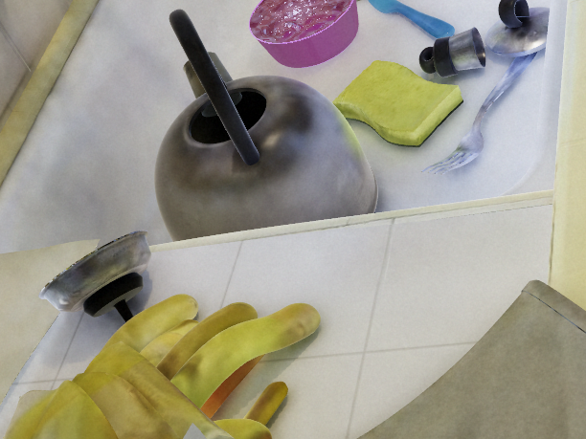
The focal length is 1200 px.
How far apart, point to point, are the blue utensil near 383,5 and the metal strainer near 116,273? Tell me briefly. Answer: Somewhere around 62.7 cm.
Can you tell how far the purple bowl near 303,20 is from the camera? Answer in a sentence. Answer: The purple bowl near 303,20 sits about 126.3 cm away.
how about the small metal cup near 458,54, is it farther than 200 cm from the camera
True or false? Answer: False.
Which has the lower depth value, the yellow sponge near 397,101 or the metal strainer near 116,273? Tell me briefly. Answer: The metal strainer, it seems.
